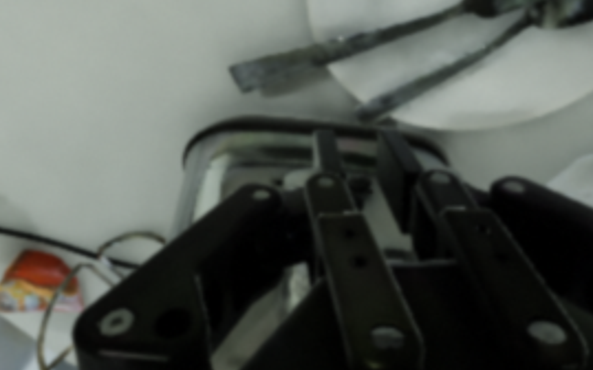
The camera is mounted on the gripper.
Can you estimate how far the orange bag at x=12, y=294 is from the silver spoon at x=547, y=9? Use centimetres.
54.2 centimetres

Tell me the distance from the camera to the orange bag at x=12, y=294. Use centimetres.
48.5 centimetres

Point x=151, y=368 is how far from point x=221, y=221? Use centimetres.
3.7 centimetres

Is point x=464, y=192 less than 20 centimetres from the camera?
yes

